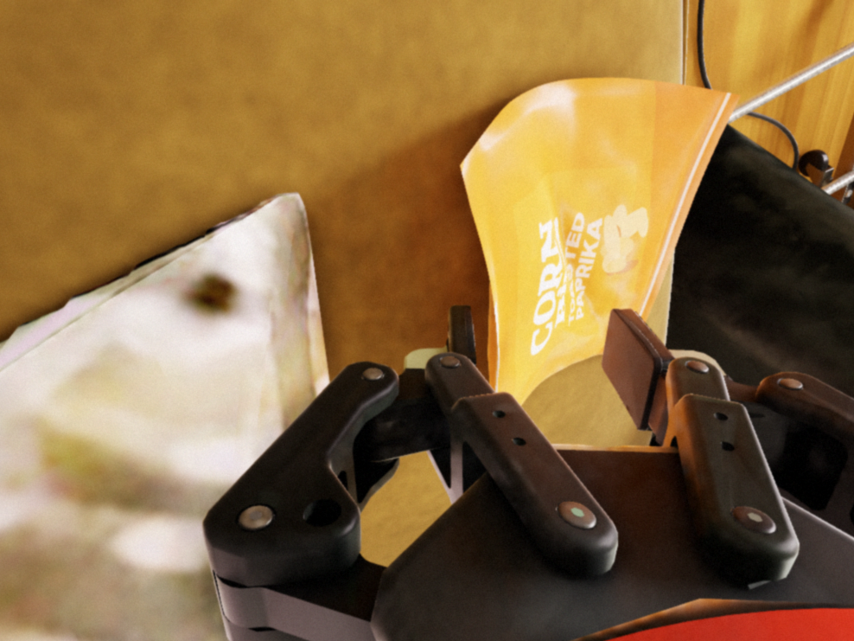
Input: Q: how far are the fingertips from the orange packet at (602, 234)?
A) 6.0 cm
B) 9.6 cm
C) 2.3 cm
D) 3.7 cm
Output: A
Input: How do I reposition the tool tip sideways and up or down so it's aimed at the surface at (376, 21)?
A) 4.9 cm to the right, 8.9 cm up
B) 4.9 cm to the left, 8.9 cm up
C) 4.9 cm to the right, 8.9 cm down
D) 4.9 cm to the left, 8.9 cm down
Output: B
Input: Please give the three-axis offset from the jaws to the surface at (590, 216).
A) 2.5 cm to the right, 2.9 cm up, 4.3 cm forward
B) 2.5 cm to the left, 2.9 cm up, 4.3 cm forward
C) 2.5 cm to the right, 2.9 cm down, 4.3 cm forward
D) 2.5 cm to the left, 2.9 cm down, 4.3 cm forward
Output: A
